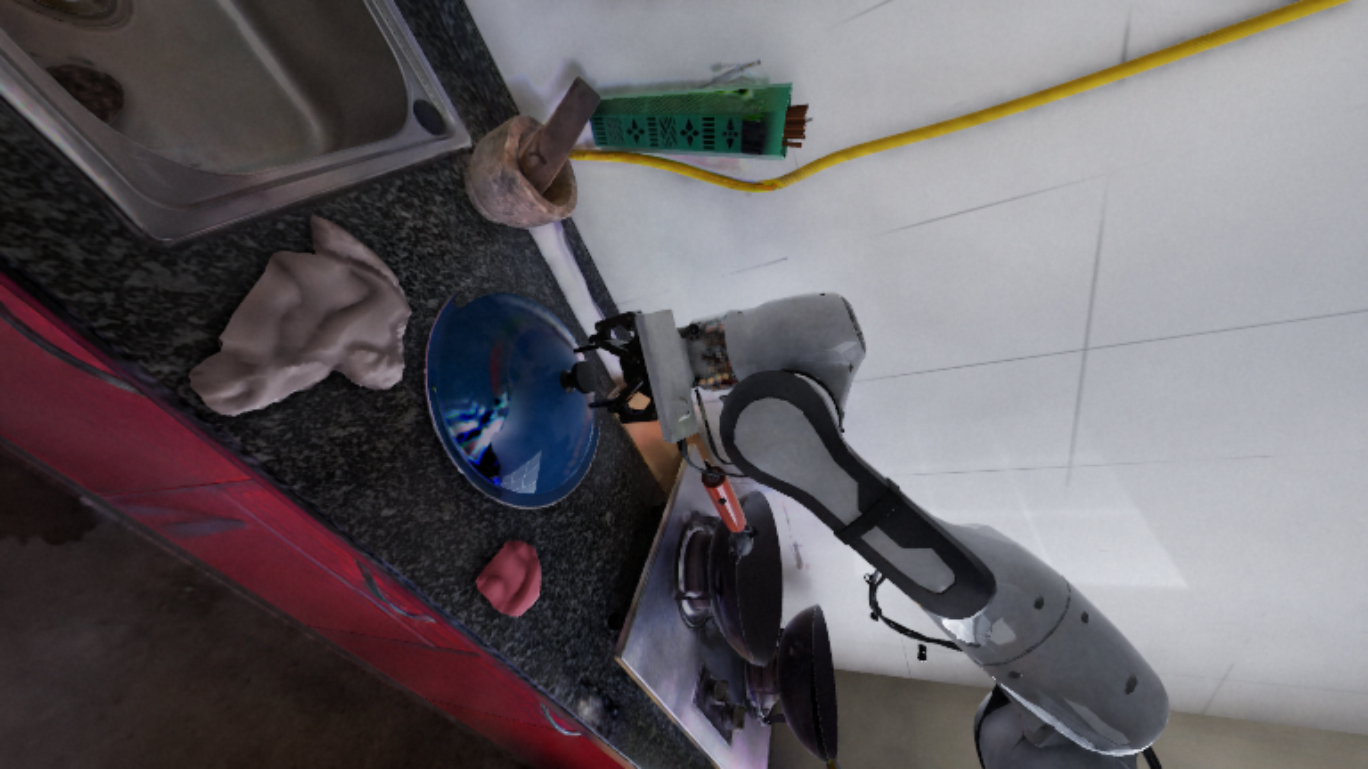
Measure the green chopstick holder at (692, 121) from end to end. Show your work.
Actual size ~ 27.3 cm
Edges: (593, 134), (806, 119)
Size in pixels = sqrt((806 - 593)**2 + (134 - 119)**2) = 214 px
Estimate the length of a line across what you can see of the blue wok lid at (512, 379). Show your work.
Actual size ~ 29.0 cm
Edges: (512, 294), (512, 507)
Size in pixels = 507 - 294 = 213 px
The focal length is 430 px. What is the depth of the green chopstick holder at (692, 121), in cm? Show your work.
Depth = focal length * actual size / size in pixels = 430 * 27.3 / 214 = 54.9 cm
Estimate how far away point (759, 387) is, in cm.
36.9
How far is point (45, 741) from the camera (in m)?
0.651
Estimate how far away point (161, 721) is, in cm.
75.1
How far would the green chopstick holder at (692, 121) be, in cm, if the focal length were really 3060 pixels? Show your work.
Depth = focal length * actual size / size in pixels = 3060 * 27.3 / 214 = 390.4 cm
